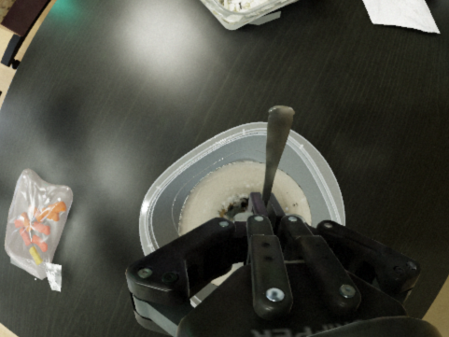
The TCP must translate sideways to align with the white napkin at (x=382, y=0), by 22.2 cm to the right.
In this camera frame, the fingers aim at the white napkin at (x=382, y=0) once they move up.
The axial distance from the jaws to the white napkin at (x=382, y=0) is 18.1 cm.
